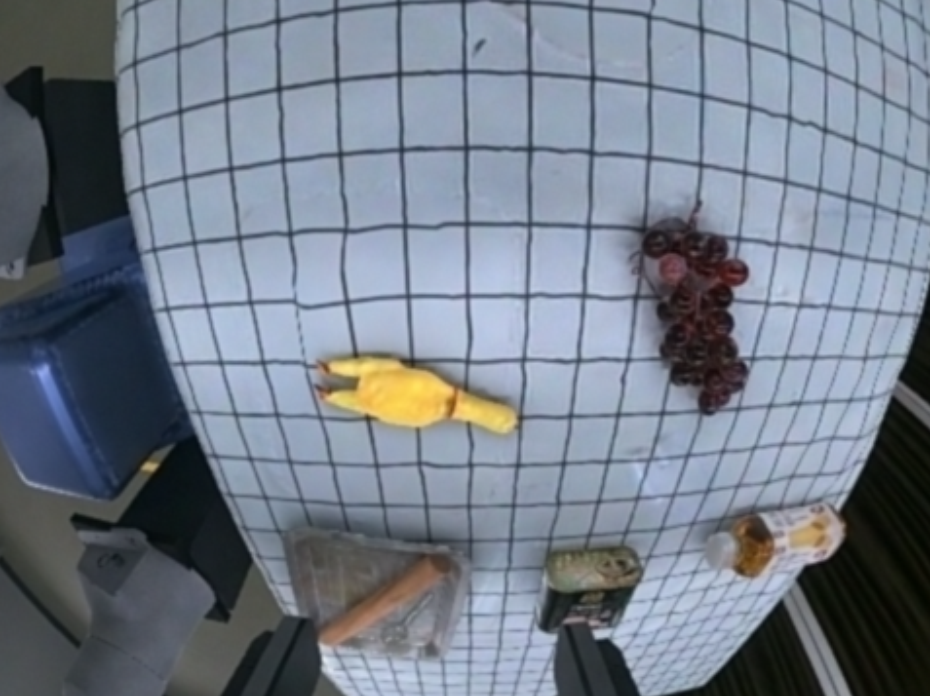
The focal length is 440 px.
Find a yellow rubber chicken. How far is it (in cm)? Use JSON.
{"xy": [383, 398], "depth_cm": 28.1}
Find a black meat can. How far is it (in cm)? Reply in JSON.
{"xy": [574, 587], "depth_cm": 35.6}
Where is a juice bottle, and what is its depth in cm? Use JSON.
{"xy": [761, 537], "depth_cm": 34.1}
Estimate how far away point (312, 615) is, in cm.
44.0
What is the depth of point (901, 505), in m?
0.55
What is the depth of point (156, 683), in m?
0.31
